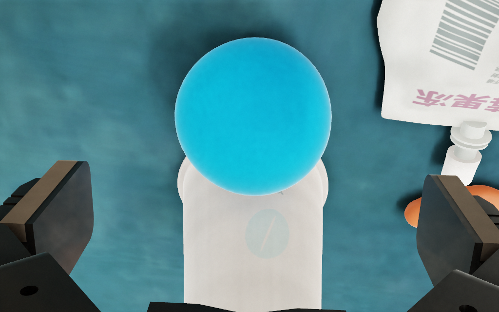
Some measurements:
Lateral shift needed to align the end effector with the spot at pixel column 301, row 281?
Around 1.7 cm right.
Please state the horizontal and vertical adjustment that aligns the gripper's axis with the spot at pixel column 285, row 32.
You'd move 1.0 cm right and 2.6 cm up.
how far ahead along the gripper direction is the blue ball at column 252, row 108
Still 5.3 cm.
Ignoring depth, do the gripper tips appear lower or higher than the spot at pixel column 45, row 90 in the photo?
In the photo, the gripper tips appear lower than the spot at pixel column 45, row 90.
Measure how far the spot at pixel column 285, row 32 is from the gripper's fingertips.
approx 10.8 cm
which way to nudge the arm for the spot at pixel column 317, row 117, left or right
Confirmed: right.
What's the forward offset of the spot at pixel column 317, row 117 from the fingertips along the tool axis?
It's 6.3 cm.
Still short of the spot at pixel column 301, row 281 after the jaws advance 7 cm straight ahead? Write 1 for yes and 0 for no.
0
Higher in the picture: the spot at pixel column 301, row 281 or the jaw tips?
In the picture, the jaw tips appear higher than the spot at pixel column 301, row 281.
